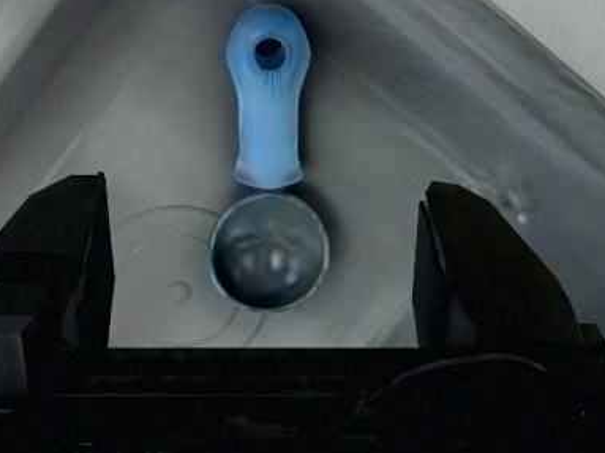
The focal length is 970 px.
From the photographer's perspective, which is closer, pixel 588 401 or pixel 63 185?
pixel 588 401

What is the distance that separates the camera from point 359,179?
11.74 inches

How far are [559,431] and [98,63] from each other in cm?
19.1

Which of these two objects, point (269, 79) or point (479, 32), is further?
point (269, 79)

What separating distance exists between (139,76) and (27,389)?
0.556ft

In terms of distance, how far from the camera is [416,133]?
0.294 metres

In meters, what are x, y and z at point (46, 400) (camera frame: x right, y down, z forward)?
(-0.035, 0.024, 0.131)

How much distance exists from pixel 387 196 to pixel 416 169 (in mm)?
12

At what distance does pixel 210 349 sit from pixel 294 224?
0.160m

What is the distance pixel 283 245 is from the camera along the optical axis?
0.301 metres

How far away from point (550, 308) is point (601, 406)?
0.015 metres

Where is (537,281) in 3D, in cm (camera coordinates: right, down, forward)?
(3.4, 0.8, 14.1)

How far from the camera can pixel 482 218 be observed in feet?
0.516

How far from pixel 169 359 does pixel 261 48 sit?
0.161m

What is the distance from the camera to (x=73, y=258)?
14.4 centimetres

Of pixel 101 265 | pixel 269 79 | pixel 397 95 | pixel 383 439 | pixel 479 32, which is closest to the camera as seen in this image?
pixel 383 439

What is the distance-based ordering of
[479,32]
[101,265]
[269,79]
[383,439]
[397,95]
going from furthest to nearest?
[397,95] > [269,79] > [479,32] > [101,265] > [383,439]

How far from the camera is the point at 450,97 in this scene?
28.3 centimetres

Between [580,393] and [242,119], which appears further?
[242,119]

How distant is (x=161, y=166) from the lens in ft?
0.958

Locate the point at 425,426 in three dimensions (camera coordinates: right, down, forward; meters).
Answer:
(0.017, 0.028, 0.135)

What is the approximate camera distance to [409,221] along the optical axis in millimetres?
305

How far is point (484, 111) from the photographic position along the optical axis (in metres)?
0.282
